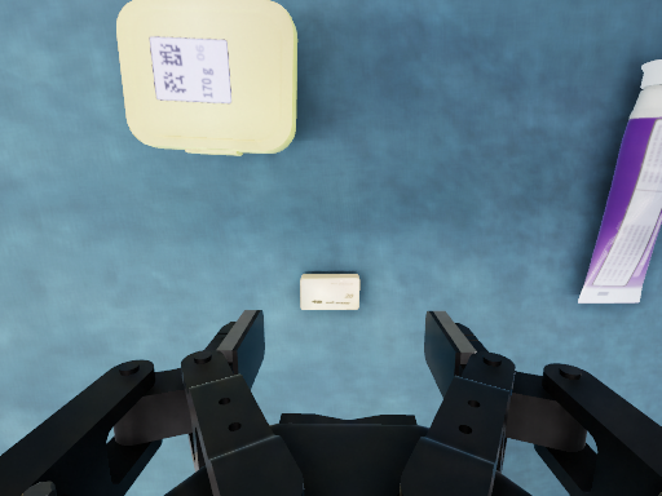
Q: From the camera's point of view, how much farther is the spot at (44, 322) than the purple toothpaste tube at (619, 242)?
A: 0.040 metres
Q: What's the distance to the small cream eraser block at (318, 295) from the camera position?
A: 0.264 metres
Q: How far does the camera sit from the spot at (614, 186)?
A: 0.247 metres
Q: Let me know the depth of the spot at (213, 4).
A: 0.176 metres
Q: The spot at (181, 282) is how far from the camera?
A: 0.278 metres
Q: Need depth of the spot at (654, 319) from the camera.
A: 0.283 metres
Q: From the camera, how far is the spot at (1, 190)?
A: 0.264 metres
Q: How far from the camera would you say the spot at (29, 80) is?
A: 0.248 metres
